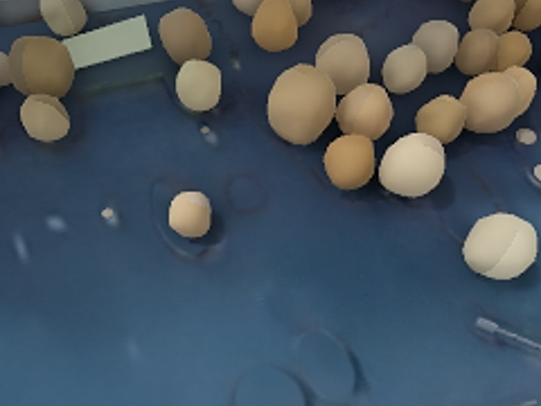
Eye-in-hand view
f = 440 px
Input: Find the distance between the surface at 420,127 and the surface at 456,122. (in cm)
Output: 1.9
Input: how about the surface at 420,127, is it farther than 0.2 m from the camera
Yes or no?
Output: yes
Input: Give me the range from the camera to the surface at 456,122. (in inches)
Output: 9.7
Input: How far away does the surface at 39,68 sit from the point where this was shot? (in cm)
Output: 25.3
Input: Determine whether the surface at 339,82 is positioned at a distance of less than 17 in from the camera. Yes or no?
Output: yes
